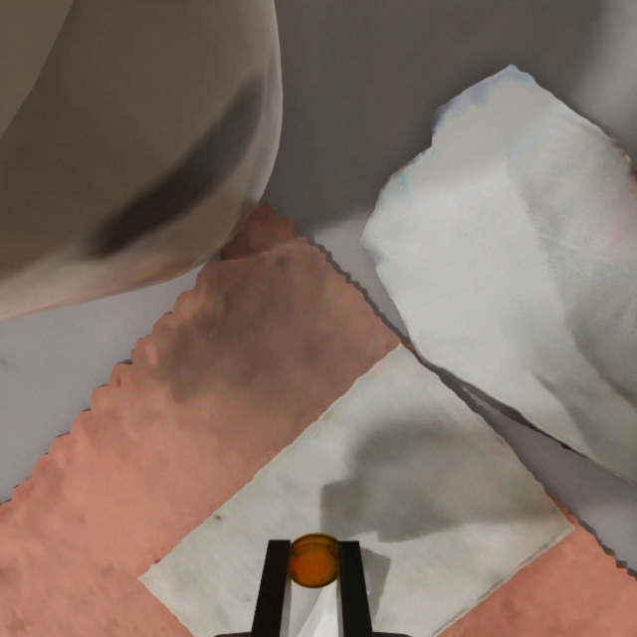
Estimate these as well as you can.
* **end effector tip to the pink towel at (90,530) distance:** 8.5 cm.
